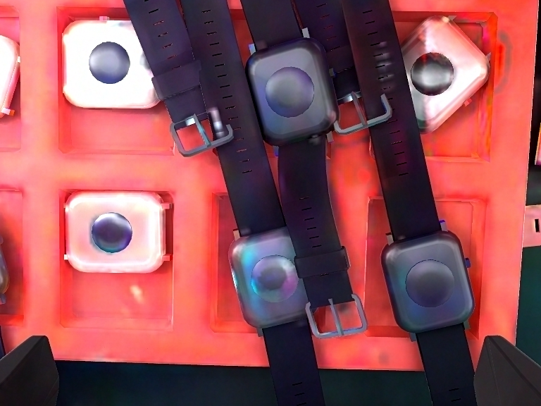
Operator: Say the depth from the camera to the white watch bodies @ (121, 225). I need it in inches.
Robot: 11.0 in or so.
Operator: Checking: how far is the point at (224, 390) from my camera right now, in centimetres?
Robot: 32.4 cm from the camera.
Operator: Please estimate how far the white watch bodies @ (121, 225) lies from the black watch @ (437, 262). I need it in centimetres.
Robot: 14.4 cm or so.
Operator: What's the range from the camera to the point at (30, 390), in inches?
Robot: Maybe 4.3 in.
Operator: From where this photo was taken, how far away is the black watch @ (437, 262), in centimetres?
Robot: The black watch @ (437, 262) sits about 26.9 cm away.
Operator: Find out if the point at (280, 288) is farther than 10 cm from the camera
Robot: Yes
